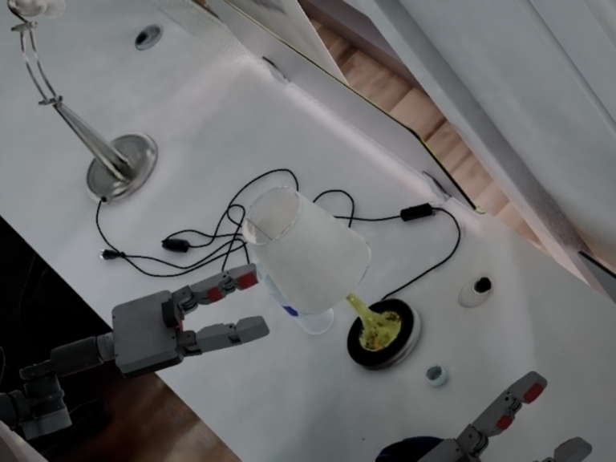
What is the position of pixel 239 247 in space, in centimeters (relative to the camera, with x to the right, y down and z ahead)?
(-12.7, 3.1, 399.8)

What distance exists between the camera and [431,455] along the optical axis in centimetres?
318.1

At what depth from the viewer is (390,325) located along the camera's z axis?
143.88 inches

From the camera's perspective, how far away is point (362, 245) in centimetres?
351.9

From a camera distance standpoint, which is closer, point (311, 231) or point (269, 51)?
point (311, 231)

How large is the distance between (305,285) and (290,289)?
0.029 m

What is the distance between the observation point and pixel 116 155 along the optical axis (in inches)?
168.92

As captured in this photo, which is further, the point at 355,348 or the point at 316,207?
the point at 355,348

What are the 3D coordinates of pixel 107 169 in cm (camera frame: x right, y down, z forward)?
(-40.2, -12.3, 432.8)

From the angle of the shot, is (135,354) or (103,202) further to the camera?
(103,202)

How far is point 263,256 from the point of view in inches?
135.58

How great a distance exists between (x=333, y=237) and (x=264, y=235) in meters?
0.133

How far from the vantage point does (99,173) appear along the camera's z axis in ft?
14.227

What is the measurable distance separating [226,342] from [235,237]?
37.2 centimetres

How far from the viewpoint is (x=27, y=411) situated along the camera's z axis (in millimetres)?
3752

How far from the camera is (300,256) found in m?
3.431

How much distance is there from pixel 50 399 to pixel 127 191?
0.631 m

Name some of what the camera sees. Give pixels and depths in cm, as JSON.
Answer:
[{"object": "table lamp", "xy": [318, 275], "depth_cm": 345.8}, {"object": "silver desk lamp", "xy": [139, 156], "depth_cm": 429.9}, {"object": "divider panel", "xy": [345, 100], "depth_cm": 385.5}]
